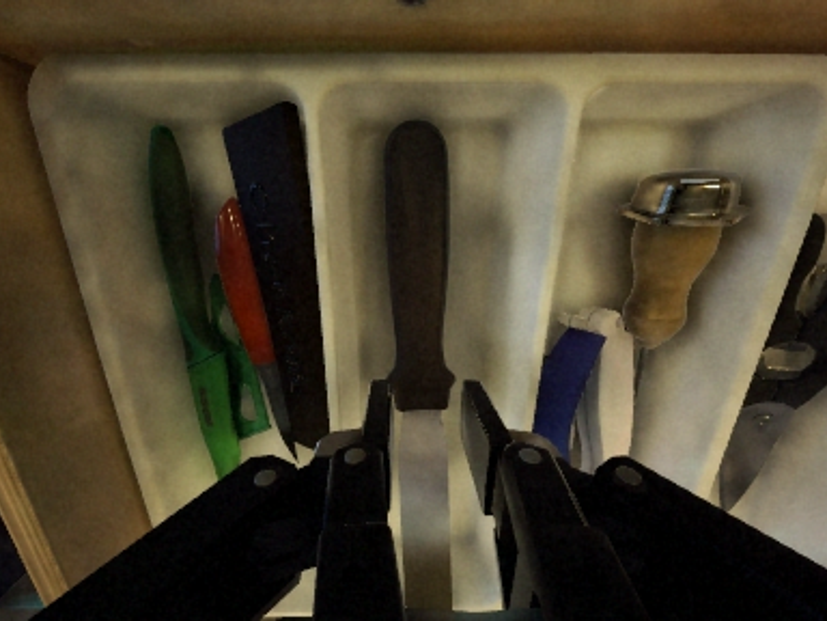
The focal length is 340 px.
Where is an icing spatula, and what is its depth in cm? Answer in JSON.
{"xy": [427, 393], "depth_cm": 16.9}
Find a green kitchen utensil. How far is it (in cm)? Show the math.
Position in the image: (237, 367)
Edges: (214, 274), (255, 435)
Apparent size = √((255 − 214)² + (435 − 274)²) = 166 px
Actual size ≈ 9.9 cm
Depth = focal length × actual size ÷ apparent size = 340 × 9.9 ÷ 166 = 20.3 cm
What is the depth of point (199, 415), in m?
0.20
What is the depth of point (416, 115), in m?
0.15
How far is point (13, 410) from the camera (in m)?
0.12
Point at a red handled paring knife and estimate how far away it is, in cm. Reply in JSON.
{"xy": [235, 272], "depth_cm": 17.2}
